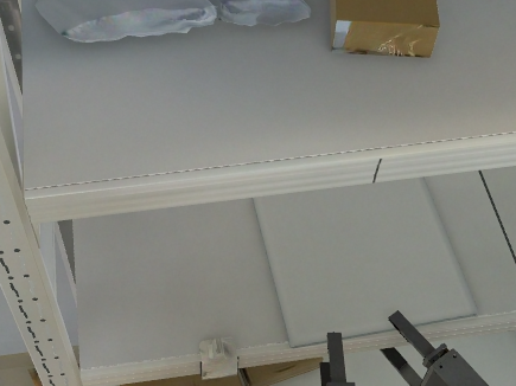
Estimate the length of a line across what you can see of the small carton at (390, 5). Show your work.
True size ≈ 12.3 cm
Edge pixels: (330, 3), (437, 8)
Size in the image = √((437 − 330)² + (8 − 3)²) = 107 px
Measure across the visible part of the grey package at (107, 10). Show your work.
True size ≈ 19.1 cm
Edge pixels: (44, 17), (207, 0)
Size in the image = √((207 − 44)² + (17 − 0)²) = 164 px
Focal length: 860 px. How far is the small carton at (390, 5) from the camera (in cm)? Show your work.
Distance = focal length × true size ÷ size in the image = 860 × 12.3 ÷ 107 = 98.9 cm
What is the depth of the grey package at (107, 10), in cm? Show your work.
Distance = focal length × true size ÷ size in the image = 860 × 19.1 ÷ 164 = 100.2 cm
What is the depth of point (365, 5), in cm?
96.6
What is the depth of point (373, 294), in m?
1.33
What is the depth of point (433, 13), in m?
0.96
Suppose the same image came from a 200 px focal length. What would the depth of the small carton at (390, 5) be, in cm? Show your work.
Distance = focal length × true size ÷ size in the image = 200 × 12.3 ÷ 107 = 23.0 cm
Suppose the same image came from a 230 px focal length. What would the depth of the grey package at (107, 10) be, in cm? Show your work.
Distance = focal length × true size ÷ size in the image = 230 × 19.1 ÷ 164 = 26.8 cm
